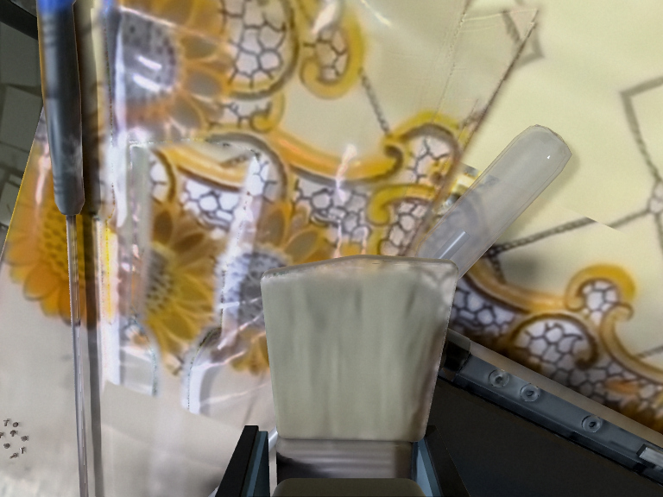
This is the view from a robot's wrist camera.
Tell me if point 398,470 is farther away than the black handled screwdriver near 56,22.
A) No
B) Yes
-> A
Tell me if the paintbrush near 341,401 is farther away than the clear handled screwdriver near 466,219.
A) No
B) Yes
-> A
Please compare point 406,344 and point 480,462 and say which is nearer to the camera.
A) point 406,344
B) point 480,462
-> A
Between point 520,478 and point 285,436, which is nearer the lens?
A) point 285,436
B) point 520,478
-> A
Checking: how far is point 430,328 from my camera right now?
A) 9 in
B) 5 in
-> B
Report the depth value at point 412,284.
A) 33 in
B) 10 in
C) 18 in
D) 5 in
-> D
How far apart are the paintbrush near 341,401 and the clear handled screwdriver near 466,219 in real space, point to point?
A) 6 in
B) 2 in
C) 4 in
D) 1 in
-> C
